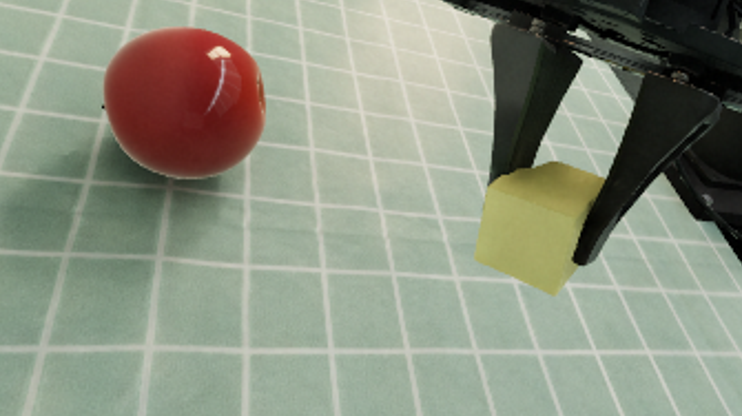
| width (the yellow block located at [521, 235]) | 36 mm |
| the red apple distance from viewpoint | 302 mm |
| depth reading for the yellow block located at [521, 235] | 225 mm |
